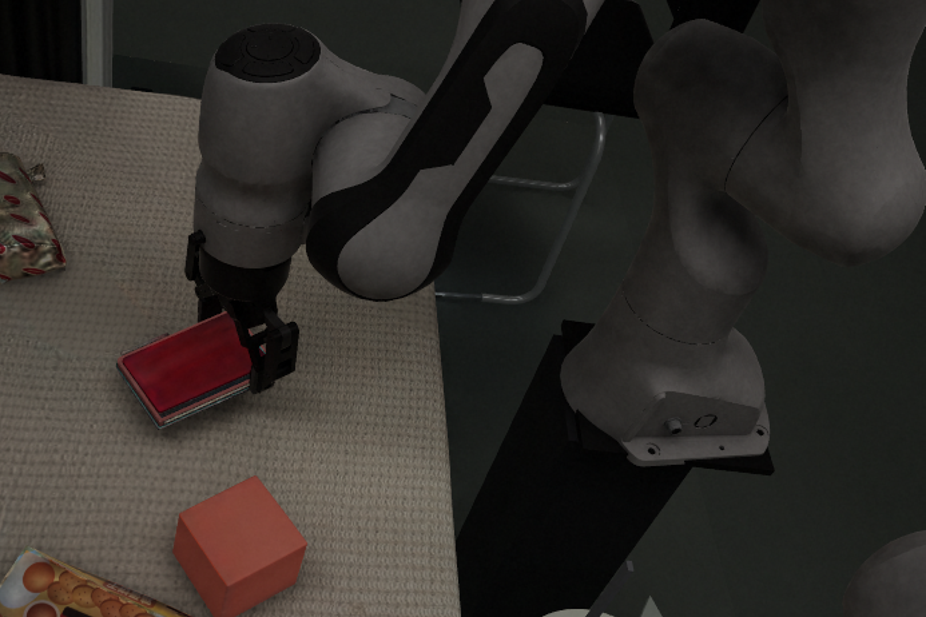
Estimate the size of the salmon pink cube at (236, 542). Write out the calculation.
Physical span ≈ 9.6 cm
Edges: (211, 496), (267, 598)
Span in pixels = sqrt((267 - 211)^2 + (598 - 496)^2) = 116 px
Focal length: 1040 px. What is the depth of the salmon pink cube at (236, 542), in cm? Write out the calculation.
Distance = focal length * physical span / span in pixels = 1040 * 9.6 / 116 = 86.1 cm
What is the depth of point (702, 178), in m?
0.846
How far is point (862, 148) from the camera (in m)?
0.744
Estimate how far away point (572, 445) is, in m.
1.029
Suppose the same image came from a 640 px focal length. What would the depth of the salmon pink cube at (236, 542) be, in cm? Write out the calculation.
Distance = focal length * physical span / span in pixels = 640 * 9.6 / 116 = 53.0 cm
